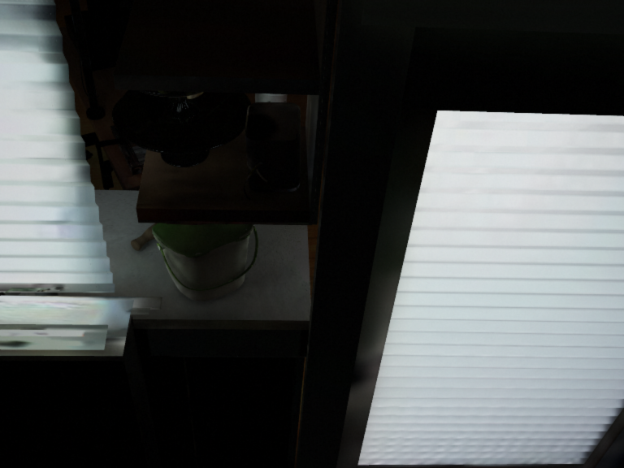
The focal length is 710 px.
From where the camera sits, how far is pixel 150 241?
2.224m

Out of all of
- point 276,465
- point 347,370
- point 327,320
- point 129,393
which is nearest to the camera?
point 327,320

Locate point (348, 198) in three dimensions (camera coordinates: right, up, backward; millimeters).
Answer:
(72, 69, -1381)

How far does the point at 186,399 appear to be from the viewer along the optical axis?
7.020ft

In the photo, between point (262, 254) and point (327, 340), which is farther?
point (262, 254)

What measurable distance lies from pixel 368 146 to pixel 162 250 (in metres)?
0.849

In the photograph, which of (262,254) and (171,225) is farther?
(262,254)

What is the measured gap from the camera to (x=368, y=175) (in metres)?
1.339

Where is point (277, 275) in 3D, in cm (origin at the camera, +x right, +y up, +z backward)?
(-10.5, -12.5, -215.8)

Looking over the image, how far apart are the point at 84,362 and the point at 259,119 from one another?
0.914m

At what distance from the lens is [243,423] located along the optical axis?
230.4cm

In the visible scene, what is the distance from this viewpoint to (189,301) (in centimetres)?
206.6

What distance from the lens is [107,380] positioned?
2053 mm

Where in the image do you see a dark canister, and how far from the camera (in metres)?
(270, 144), 1.534 metres

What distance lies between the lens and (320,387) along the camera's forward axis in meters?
1.857

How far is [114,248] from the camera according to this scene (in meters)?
2.195

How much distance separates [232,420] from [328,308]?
2.772 feet

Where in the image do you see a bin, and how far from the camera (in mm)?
[217, 270], 1983 mm

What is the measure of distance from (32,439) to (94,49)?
1.677m
